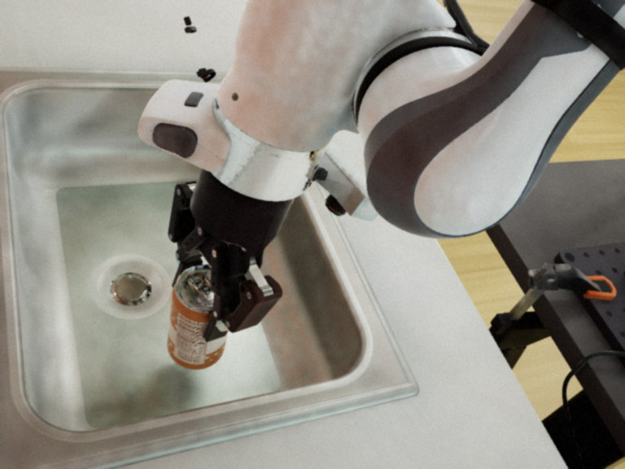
What's the range from the camera to pixel (540, 306)? I need it in inches. Digits only.
Answer: 26
Estimate the depth separation of pixel (400, 387) relative to pixel (371, 50). I need it in inches. Digits only.
Answer: 7
Which of pixel (508, 47) and pixel (376, 78) is the camera farther from?
Answer: pixel (376, 78)
